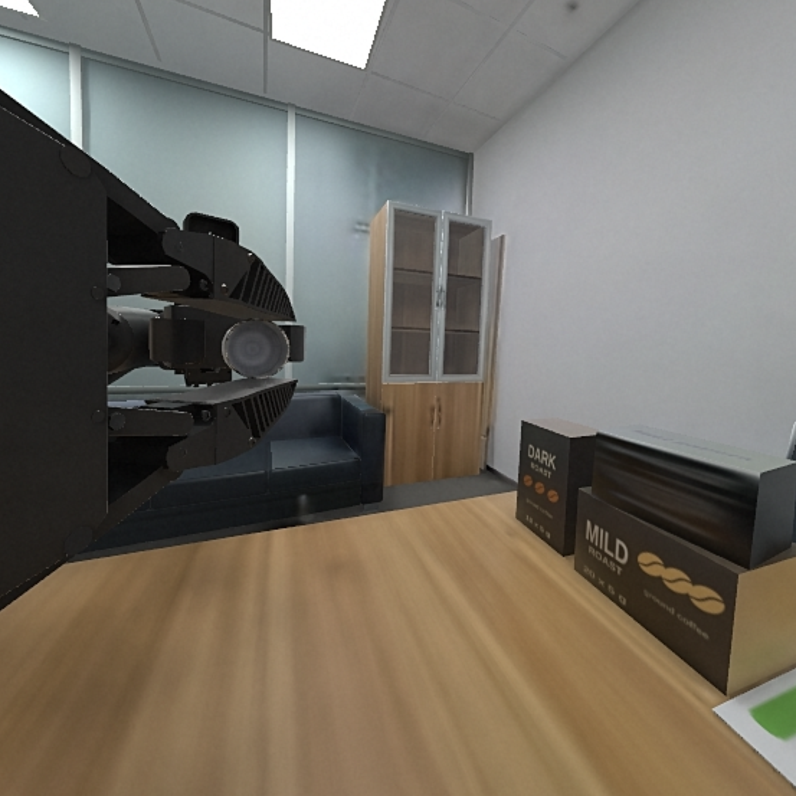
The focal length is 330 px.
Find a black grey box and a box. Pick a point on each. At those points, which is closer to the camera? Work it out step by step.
Black grey box: pixel (647, 468), depth ~ 31.7 cm
Box: pixel (708, 611), depth ~ 26.4 cm
Comparison: 26.4 < 31.7
Closer: box
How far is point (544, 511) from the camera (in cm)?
44.8
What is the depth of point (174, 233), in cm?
9.8
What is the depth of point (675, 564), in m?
0.287
